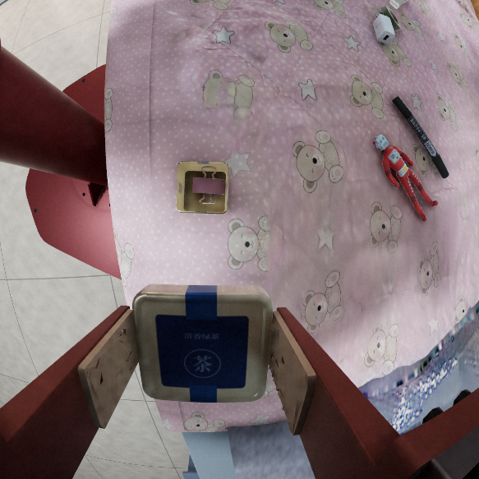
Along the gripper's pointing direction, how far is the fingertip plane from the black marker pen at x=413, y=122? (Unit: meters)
It's 0.168 m.
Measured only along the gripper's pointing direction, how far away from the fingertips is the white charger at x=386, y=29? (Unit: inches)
Close to 6.1 in.
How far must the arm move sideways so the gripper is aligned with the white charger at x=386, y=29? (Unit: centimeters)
Close to 25.7 cm right.
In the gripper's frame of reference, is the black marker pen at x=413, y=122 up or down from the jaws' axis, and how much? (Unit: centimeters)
Move 17.0 cm up.
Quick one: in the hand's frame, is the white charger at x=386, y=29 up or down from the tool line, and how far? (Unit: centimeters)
The gripper should go 31.8 cm up.
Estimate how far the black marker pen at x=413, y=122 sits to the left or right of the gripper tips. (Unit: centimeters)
Should be 27.6 cm right.
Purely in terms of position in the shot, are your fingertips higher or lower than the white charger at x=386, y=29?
The fingertips are lower in the shot.
